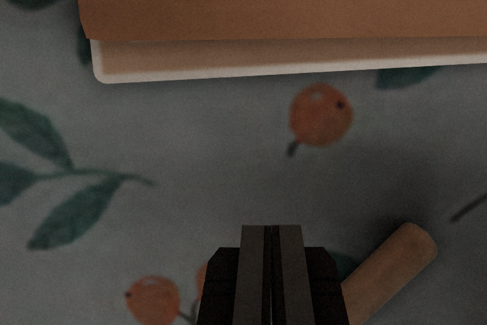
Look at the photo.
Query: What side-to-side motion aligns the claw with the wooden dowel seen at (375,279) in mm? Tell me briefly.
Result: Just about 39 mm right.
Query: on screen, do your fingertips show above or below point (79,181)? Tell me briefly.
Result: The fingertips appear below point (79,181) in the photo.
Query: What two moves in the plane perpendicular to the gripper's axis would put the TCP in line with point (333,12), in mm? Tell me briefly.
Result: It's 20 mm right and 44 mm up.
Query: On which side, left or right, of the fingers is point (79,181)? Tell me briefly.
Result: The answer is left.
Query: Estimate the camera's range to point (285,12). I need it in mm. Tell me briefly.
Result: Maybe 148 mm.
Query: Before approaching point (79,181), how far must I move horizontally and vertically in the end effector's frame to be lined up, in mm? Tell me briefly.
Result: Go 70 mm left and 17 mm down.
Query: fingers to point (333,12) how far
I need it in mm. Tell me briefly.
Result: Around 85 mm to point (333,12).
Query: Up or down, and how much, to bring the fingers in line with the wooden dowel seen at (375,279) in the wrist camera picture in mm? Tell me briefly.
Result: Estimate: 46 mm down.
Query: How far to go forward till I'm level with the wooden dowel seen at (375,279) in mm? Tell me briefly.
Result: Close to 50 mm.
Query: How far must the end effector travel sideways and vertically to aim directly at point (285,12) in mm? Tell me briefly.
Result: 5 mm right and 44 mm up should do it.
